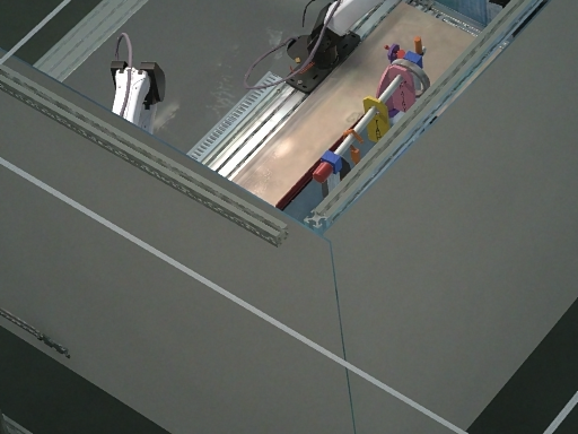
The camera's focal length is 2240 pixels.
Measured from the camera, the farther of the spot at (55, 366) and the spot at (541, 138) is the spot at (55, 366).
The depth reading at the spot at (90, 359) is 4.55 meters.
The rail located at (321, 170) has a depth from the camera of 4.35 meters.
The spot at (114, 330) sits 4.37 meters from the camera.
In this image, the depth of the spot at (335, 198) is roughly 3.59 meters.
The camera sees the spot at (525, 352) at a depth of 4.54 meters.
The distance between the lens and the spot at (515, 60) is 3.79 meters.
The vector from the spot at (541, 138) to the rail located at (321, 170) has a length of 0.50 meters.
